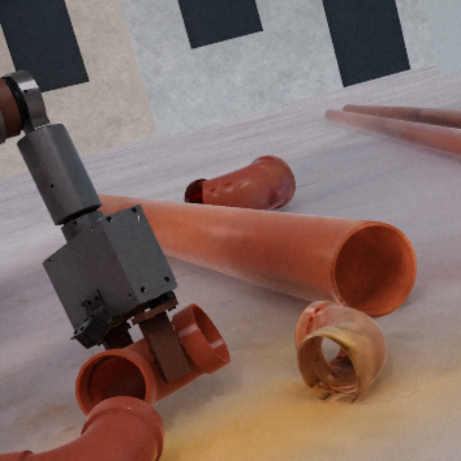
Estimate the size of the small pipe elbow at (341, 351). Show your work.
Real size ~ 8.1 cm
Edge pixels: (295, 346), (386, 357)
Apparent size = sqrt((386 - 295)**2 + (357 - 346)**2) = 92 px
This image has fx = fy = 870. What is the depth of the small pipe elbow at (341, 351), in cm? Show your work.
Depth = focal length * real size / apparent size = 870 * 8.1 / 92 = 76.6 cm
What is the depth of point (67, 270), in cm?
82.9
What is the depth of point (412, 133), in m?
2.418
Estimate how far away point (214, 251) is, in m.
1.317
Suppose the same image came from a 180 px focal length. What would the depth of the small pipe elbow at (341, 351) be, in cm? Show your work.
Depth = focal length * real size / apparent size = 180 * 8.1 / 92 = 15.8 cm
